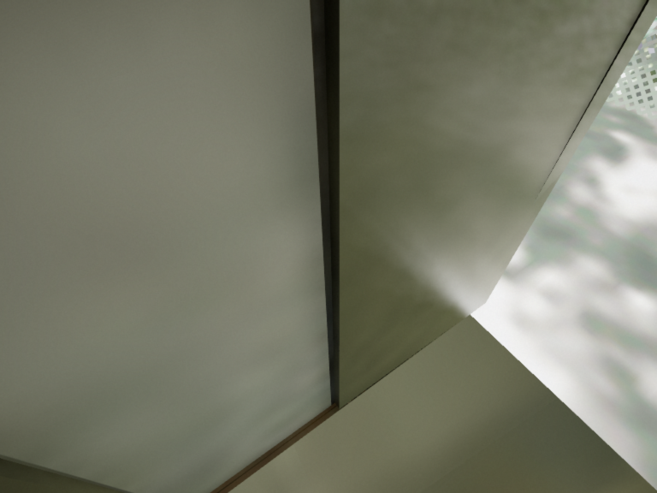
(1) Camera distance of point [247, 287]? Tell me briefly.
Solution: In camera coordinates, point [247, 287] has a depth of 90.4 cm.
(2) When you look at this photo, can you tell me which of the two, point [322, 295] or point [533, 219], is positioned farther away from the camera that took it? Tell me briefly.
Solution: Ranking point [322, 295] and point [533, 219] by depth, the farther comes out as point [533, 219].
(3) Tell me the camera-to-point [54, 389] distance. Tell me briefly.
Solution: The range from the camera to point [54, 389] is 75.0 cm.
